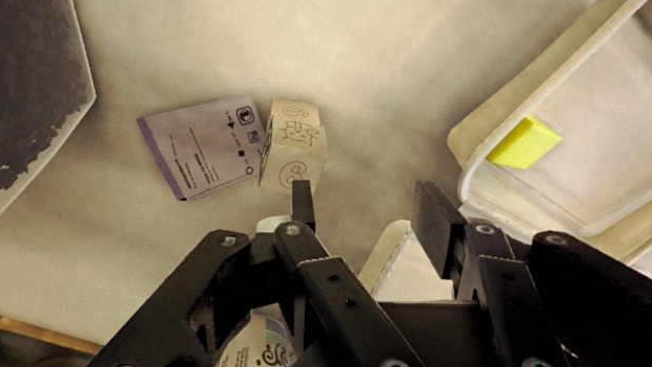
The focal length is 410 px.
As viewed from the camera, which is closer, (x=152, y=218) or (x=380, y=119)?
(x=380, y=119)

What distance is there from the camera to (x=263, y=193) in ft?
0.979

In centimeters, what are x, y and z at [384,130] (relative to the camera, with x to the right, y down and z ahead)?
(3.7, -3.6, 27.4)

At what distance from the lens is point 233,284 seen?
0.117 m

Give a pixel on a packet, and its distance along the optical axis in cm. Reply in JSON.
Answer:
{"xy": [181, 137], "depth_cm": 25.8}

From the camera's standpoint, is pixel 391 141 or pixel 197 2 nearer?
pixel 197 2

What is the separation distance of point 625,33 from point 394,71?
11.8 cm

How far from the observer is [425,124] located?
0.900ft

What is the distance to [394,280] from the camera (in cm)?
27.8

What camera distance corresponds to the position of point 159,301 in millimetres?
91

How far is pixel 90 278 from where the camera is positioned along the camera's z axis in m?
0.339

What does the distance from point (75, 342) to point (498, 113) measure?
41.3 cm

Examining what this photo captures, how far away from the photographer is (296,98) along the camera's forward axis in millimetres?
254

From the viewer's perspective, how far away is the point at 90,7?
209mm

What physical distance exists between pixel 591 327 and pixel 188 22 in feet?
0.723

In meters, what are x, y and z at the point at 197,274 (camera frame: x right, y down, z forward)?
(-0.032, 0.022, 0.101)

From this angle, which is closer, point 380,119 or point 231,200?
point 380,119

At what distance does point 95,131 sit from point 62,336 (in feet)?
0.788
